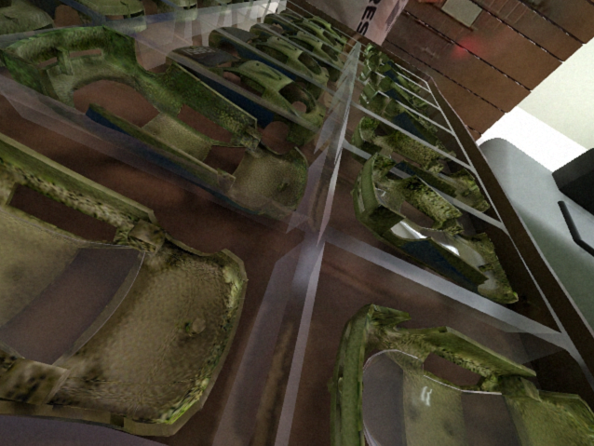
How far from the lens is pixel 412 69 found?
1.401 feet

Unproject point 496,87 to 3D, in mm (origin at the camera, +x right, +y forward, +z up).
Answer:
(666, 754, 453)

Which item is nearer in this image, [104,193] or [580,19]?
[104,193]

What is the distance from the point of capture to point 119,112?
0.125m

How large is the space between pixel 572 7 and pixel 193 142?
3.509 ft

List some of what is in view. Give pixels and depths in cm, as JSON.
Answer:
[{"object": "green toy car shell", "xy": [55, 78], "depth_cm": 9.8}]

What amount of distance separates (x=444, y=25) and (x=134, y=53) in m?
0.937

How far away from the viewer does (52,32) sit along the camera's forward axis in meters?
0.092

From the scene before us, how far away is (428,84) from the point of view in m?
0.422

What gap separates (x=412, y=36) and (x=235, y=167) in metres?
0.907

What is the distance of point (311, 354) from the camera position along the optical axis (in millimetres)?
88

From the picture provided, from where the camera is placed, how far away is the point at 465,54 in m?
0.719

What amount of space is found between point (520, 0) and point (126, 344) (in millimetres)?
1080

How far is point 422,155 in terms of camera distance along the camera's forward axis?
208mm

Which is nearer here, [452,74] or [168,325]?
[168,325]

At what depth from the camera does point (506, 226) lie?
0.170 m

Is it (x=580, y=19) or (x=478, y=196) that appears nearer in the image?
(x=478, y=196)

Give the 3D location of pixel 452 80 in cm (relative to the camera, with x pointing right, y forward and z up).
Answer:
(53.3, 77.4, 48.8)
